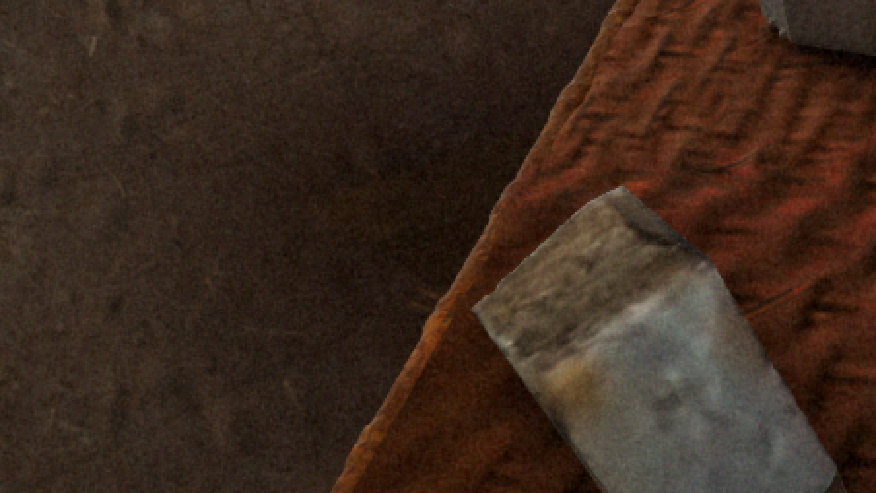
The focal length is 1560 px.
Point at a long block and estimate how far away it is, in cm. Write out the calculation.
Pixel: (671, 410)
Edges: (573, 450), (749, 323)
Apparent span = sqrt((749 - 573)^2 + (450 - 323)^2) = 217 px
Physical span: about 3.4 cm
Depth = focal length * physical span / apparent span = 1560 * 3.4 / 217 = 24.4 cm
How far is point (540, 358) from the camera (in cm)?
26.0
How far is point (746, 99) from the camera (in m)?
0.351
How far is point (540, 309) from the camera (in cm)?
27.7
